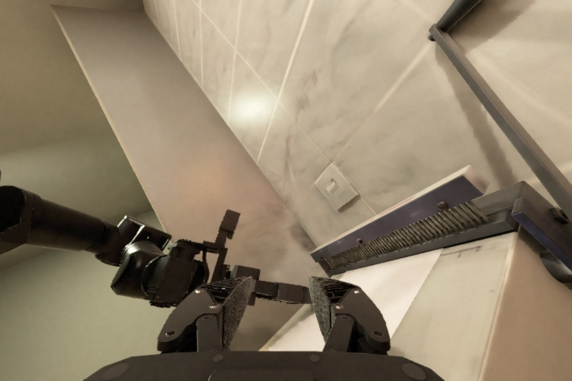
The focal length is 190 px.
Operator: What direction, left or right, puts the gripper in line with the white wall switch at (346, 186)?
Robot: The white wall switch at (346, 186) is positioned to the gripper's right.
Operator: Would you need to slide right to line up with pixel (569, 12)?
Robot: yes
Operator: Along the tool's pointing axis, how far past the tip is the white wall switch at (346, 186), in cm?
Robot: Moving straight along its axis, the tool tip reaches the level of the white wall switch at (346, 186) after 37 cm.
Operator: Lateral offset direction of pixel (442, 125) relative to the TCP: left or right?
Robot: Relative to the gripper, pixel (442, 125) is on the right.
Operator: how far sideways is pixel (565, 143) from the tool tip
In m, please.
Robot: Relative to the jaws, the side-to-side position of pixel (565, 143) is 0.37 m to the right.
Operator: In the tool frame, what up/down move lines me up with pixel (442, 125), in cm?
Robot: The up/down move of the end effector in its own frame that lines it up with pixel (442, 125) is 21 cm up.
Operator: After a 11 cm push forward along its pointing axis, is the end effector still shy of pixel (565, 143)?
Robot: no
